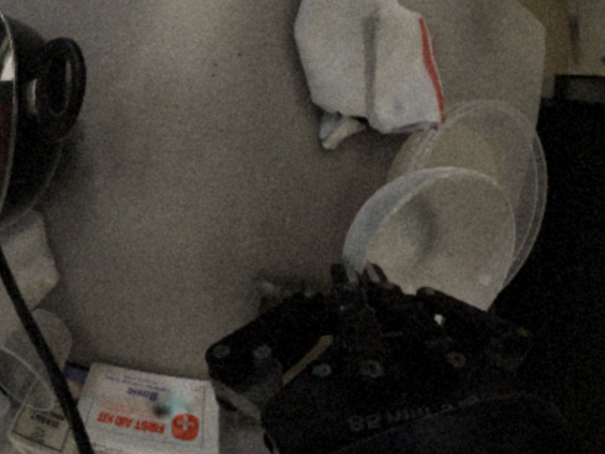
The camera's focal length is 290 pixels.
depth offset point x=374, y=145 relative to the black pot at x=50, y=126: 7 inches
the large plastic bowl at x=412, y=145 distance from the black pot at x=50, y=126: 12 inches
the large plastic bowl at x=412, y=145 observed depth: 10 inches
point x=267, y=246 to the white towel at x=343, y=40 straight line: 9 inches
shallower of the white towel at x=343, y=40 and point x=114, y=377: the white towel at x=343, y=40
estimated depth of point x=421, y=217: 9 inches
